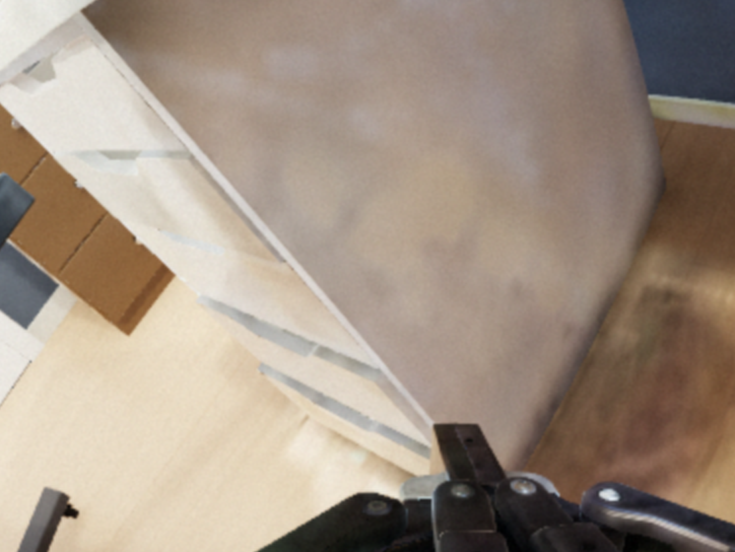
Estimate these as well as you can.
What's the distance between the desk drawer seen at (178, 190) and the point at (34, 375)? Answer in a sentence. Measured point to point, the desk drawer seen at (178, 190) and the point at (34, 375) are 1535 millimetres apart.
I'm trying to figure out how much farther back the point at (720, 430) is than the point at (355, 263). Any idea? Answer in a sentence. In this image, the point at (720, 430) is behind the point at (355, 263) by roughly 182 millimetres.
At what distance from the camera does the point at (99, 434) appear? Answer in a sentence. Along the camera's viewing axis, the point at (99, 434) is 1265 millimetres out.
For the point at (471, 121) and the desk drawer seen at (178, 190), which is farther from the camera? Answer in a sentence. Checking the point at (471, 121) against the desk drawer seen at (178, 190), the farther from the camera turns out to be the point at (471, 121).
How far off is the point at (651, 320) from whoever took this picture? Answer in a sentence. In camera coordinates, the point at (651, 320) has a depth of 785 millimetres.
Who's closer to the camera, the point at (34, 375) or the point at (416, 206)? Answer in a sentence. Between the point at (34, 375) and the point at (416, 206), the one closer to the camera is the point at (416, 206).
